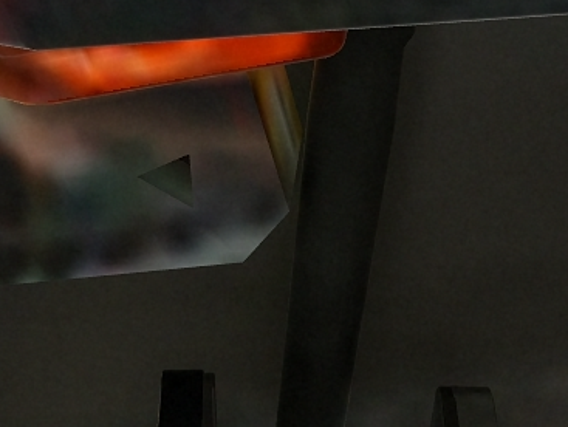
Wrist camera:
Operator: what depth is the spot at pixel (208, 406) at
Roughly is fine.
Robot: The camera is separated from the spot at pixel (208, 406) by 0.12 m.
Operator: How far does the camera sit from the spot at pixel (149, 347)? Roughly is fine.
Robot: The image puts the spot at pixel (149, 347) at a depth of 0.14 m.
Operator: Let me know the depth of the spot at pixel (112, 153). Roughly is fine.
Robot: Measured from the camera, the spot at pixel (112, 153) is 0.11 m away.
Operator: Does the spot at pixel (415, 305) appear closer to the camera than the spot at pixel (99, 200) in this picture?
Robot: Nope
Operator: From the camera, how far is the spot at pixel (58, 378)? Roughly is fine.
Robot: Measured from the camera, the spot at pixel (58, 378) is 0.15 m away.
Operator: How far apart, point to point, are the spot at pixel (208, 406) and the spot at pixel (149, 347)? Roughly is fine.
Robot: The direct distance between the spot at pixel (208, 406) and the spot at pixel (149, 347) works out to 0.03 m.
